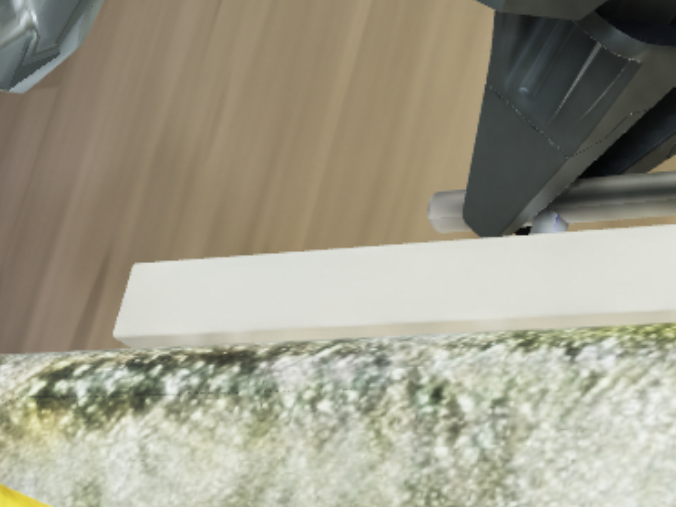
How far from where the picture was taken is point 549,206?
601 mm

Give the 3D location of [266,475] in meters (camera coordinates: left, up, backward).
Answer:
(0.013, -0.041, -0.500)

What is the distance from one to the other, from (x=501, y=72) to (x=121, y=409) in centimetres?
11.9

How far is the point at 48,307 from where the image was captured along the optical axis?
1.949 metres

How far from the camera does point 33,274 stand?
6.483 feet

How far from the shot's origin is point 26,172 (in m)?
2.036

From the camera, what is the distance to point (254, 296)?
0.591m

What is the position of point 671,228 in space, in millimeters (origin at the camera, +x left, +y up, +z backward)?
(-64, 5, -524)

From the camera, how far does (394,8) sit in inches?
73.01

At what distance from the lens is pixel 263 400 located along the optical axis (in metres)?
0.510

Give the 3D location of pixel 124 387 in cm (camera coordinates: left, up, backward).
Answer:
(4.2, -2.6, -53.6)

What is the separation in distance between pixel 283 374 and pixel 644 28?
0.109 metres

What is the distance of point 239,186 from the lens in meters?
1.875

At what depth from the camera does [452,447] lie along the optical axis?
0.474 metres
